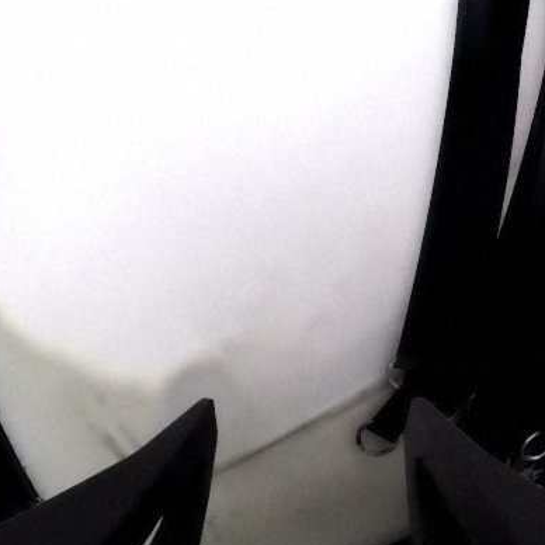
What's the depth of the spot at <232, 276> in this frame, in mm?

219 millimeters.

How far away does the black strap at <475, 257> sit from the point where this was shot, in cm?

19.8 centimeters.

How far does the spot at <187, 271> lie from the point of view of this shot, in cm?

22.1 centimeters.

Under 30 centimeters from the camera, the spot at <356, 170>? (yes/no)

Yes.

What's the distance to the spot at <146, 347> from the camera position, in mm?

233 millimeters.

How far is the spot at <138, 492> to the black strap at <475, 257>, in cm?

18.4 centimeters.

